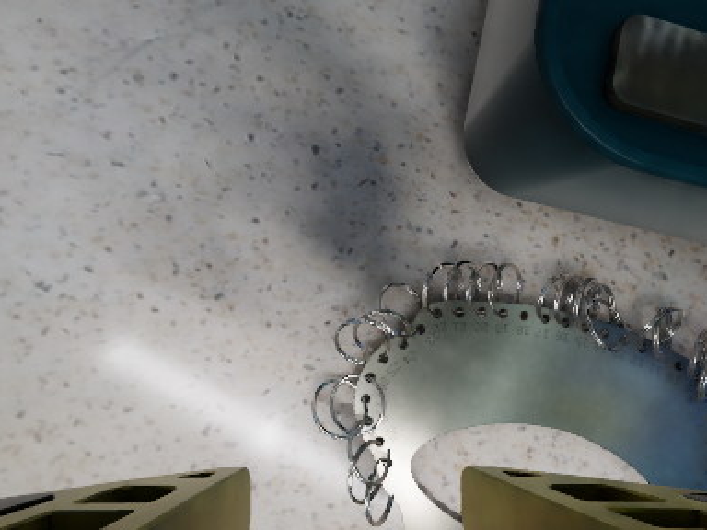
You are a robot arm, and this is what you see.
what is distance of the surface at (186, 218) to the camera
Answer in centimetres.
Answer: Roughly 13.3 centimetres
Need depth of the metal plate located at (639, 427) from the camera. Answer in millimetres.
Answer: Roughly 150 millimetres
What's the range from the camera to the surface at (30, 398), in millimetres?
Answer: Roughly 121 millimetres
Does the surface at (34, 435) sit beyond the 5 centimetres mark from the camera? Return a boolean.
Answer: True
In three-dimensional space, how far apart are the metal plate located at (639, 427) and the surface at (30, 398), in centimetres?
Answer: Roughly 25.1 centimetres
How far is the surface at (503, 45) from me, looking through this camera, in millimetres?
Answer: Roughly 116 millimetres
